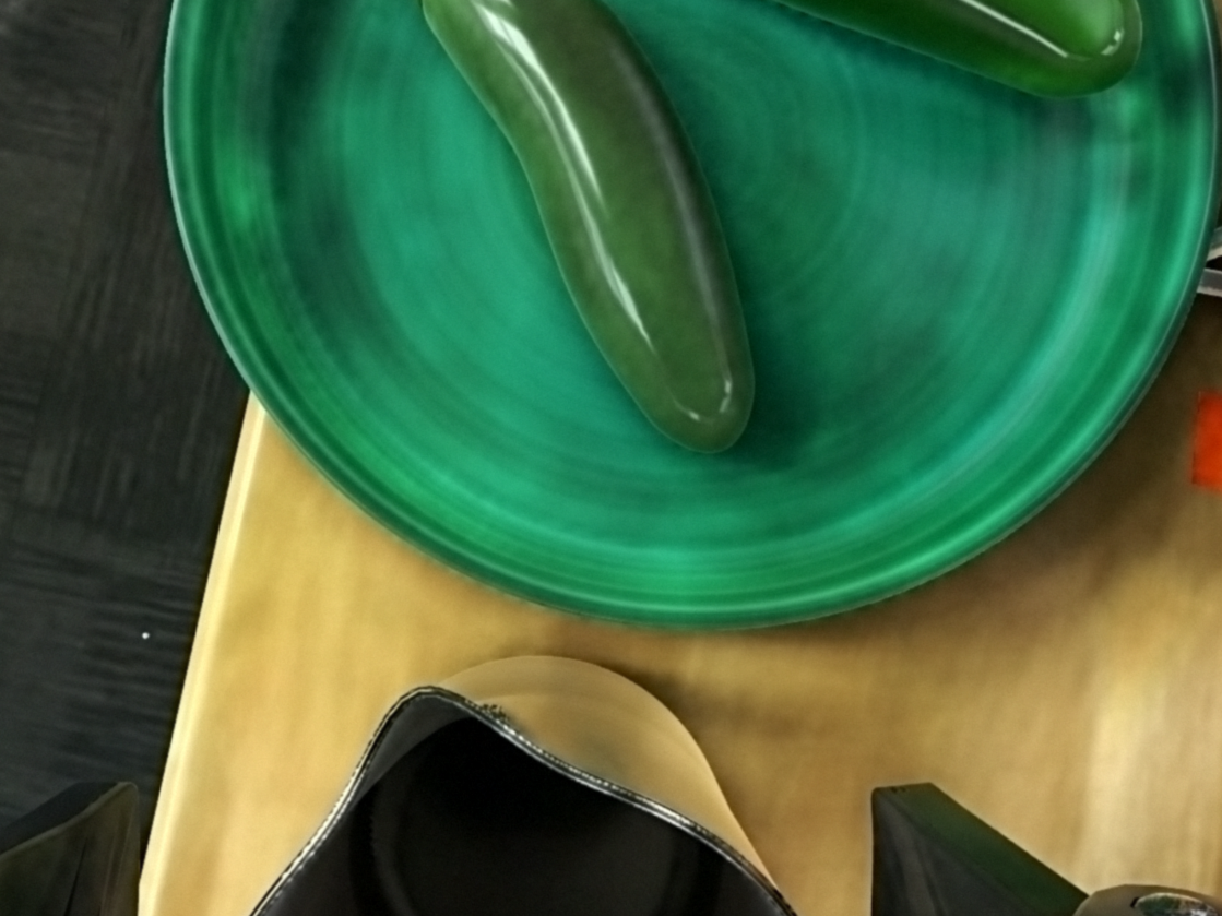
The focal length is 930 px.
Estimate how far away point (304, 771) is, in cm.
18.0
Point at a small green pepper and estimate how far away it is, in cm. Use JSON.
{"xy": [616, 211], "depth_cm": 15.3}
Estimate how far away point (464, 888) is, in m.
0.178
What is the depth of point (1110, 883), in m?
0.179
